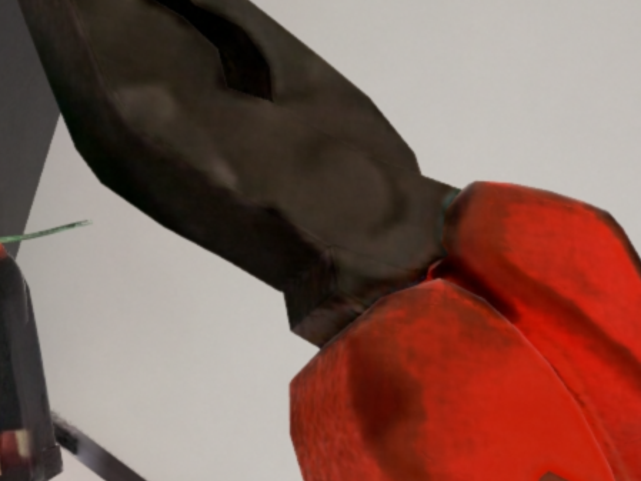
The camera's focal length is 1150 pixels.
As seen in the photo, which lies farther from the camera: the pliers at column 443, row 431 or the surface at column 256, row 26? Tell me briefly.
The surface at column 256, row 26, it's more distant.
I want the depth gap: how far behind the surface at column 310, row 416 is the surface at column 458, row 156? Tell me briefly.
19.1 inches more distance.
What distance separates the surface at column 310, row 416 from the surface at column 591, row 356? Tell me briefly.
~1.5 inches
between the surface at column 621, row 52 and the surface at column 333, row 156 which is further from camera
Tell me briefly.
That would be the surface at column 621, row 52.
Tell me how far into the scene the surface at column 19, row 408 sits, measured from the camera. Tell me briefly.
I'd estimate 24.5 inches.
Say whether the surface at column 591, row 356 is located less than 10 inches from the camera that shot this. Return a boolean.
true
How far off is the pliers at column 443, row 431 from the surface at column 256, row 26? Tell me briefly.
My estimate is 2.2 inches.
